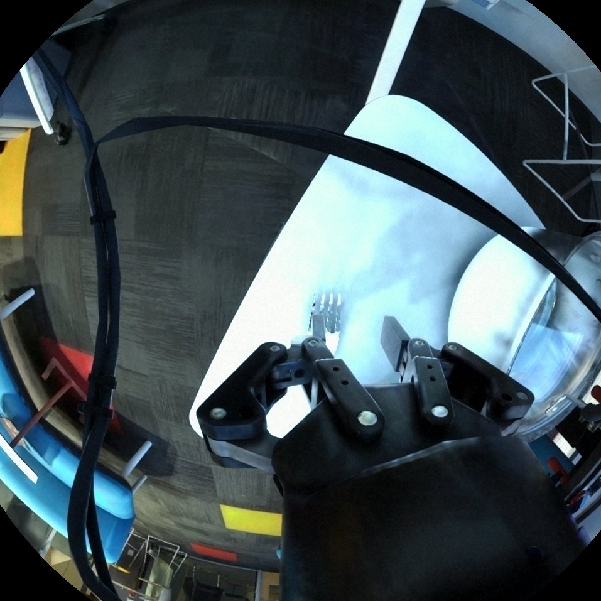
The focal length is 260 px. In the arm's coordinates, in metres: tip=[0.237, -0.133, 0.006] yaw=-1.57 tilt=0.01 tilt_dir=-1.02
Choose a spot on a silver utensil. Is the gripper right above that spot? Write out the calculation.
Silver utensil: pixel (330, 343)
Where the gripper would land: (345, 310)
Gap right in the image ≈ -0.010 m
Gap up in the image ≈ -0.028 m
Image right, in the arm's axes = (cos(yaw), sin(yaw)) = (cos(-1.57), sin(-1.57)) = (0.001, -1.000)
Image up, in the arm's axes = (-sin(yaw), cos(yaw)) = (1.000, 0.001)
Move = gap right · image right + gap up · image up = -0.010 · (0.001, -1.000) + (-0.028) · (1.000, 0.001) = (-0.028, 0.010) m
Target = tip + move = (0.237, -0.133) + (-0.028, 0.010) = (0.209, -0.123) m
Distance to move = √((-0.028)² + 0.010²) = 0.030 m
Lined up (within 0.02 m)? 0.030 ≥ 0.02, so no
